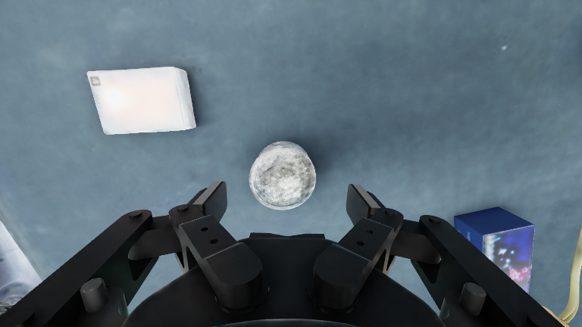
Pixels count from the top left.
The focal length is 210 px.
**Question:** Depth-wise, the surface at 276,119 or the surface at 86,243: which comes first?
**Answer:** Looks like the surface at 276,119.

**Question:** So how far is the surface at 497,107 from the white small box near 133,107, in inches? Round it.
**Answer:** approx 14 inches

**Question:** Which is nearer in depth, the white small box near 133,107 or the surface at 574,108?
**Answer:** It looks like the white small box near 133,107 is nearer.

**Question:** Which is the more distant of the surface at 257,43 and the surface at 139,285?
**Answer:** The surface at 257,43, by depth.

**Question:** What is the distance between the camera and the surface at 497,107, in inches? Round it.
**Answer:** I'd estimate 8 inches.

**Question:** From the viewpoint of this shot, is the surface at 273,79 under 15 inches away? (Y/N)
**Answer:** Y

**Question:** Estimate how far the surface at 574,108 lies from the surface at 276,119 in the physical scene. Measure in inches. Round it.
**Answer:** My estimate is 12 inches.

